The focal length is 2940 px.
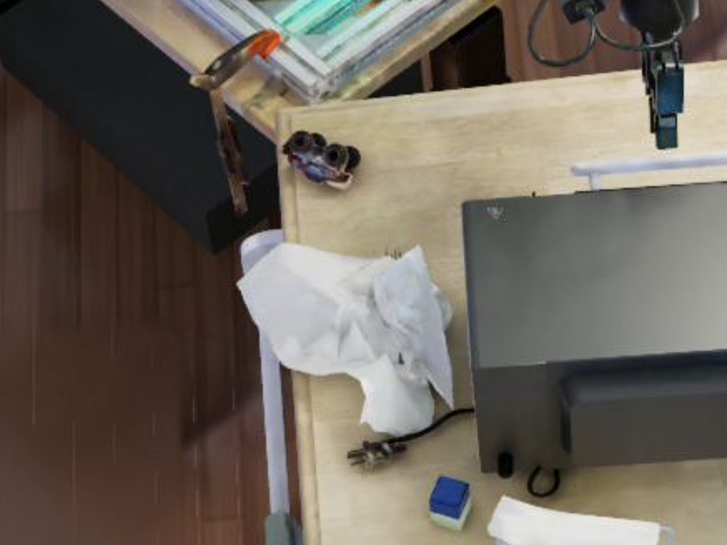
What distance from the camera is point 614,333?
2809 millimetres

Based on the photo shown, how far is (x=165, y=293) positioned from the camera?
4271 millimetres

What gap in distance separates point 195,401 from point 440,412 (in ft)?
3.850

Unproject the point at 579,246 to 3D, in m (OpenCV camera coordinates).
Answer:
(0.211, -0.025, 2.875)

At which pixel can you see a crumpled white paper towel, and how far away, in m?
[391,299], 3.025 m

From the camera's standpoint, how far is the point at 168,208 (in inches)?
162.93

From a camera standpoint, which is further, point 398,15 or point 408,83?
point 408,83

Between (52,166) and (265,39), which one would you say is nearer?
(265,39)

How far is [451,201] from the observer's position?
318.4cm

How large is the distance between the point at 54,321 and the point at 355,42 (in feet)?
3.488

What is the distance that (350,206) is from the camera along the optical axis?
3192mm

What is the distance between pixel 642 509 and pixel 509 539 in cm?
25.4

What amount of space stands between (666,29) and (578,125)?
0.403 metres

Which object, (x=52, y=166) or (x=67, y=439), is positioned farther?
(x=52, y=166)

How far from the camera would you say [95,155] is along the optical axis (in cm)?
444.0

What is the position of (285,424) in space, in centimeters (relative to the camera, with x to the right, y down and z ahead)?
(-11.0, 21.3, 411.3)

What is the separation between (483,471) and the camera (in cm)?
294.5

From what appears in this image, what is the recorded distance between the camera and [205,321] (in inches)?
166.69

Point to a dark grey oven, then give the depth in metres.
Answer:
(666,294), 2.831 metres

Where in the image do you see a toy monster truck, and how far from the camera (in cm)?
(313, 147), 319.8 cm
